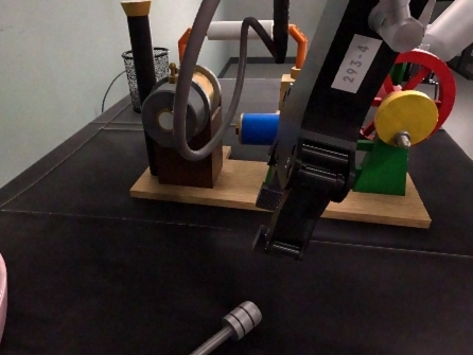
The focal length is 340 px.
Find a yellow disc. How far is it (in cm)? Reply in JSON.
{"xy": [414, 111], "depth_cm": 29.4}
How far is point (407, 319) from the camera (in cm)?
24.9
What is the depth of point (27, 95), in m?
0.885
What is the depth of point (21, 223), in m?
0.374
